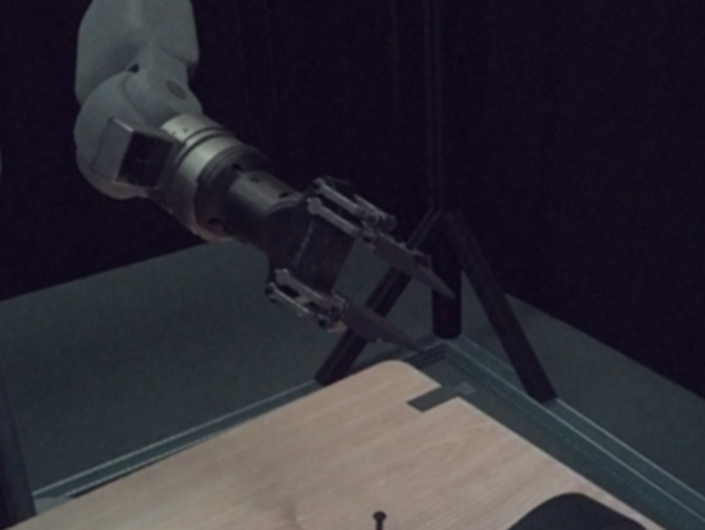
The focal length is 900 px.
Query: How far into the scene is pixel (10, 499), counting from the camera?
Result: ~0.92 metres.
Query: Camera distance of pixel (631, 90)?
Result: ~1.81 metres.
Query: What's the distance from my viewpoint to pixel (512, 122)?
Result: ~2.12 metres.
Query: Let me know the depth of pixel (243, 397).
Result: ~1.94 metres.
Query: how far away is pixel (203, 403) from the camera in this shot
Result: ~1.93 metres.
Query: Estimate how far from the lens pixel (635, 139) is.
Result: ~1.84 metres.
